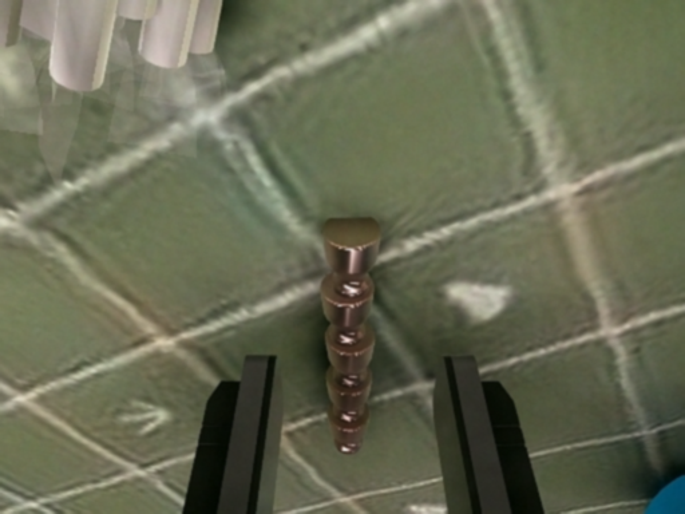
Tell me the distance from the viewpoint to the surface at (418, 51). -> 9.2 centimetres
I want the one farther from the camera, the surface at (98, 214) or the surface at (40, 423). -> The surface at (40, 423)
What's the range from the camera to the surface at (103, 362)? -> 15.1 centimetres
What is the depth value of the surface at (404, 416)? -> 16.7 centimetres
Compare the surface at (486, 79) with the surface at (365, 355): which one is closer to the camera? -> The surface at (486, 79)
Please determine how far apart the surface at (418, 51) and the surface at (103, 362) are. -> 11.2 centimetres
